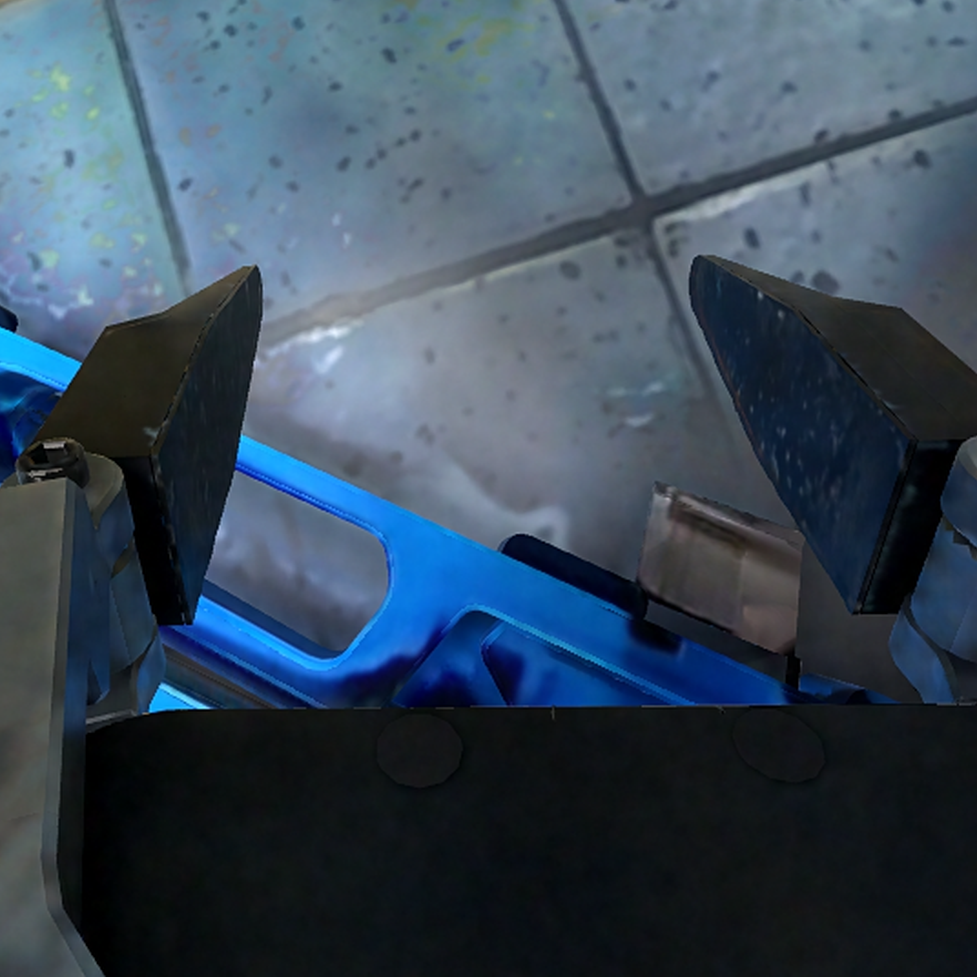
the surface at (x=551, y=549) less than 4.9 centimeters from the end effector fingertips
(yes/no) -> No.
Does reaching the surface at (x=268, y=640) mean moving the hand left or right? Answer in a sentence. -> Compared with the jaws, the surface at (x=268, y=640) is off to the left.
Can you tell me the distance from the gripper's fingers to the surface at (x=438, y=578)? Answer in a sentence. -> The gap between the jaw tips and the surface at (x=438, y=578) is about 11.0 centimeters.
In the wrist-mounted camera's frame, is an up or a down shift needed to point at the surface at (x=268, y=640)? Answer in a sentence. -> For the jaws to point directly at the surface at (x=268, y=640), the camera frame direction is down.
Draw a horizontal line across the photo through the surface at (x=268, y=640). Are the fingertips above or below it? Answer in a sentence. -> The fingertips appear above the surface at (x=268, y=640) in the photo.
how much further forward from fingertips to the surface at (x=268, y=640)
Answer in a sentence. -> The fingertips would come level with the surface at (x=268, y=640) after a forward move of 3.5 centimeters.
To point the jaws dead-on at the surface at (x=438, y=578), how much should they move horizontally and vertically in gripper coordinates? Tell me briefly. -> It's 0.1 centimeters to the left and 10.1 centimeters down.
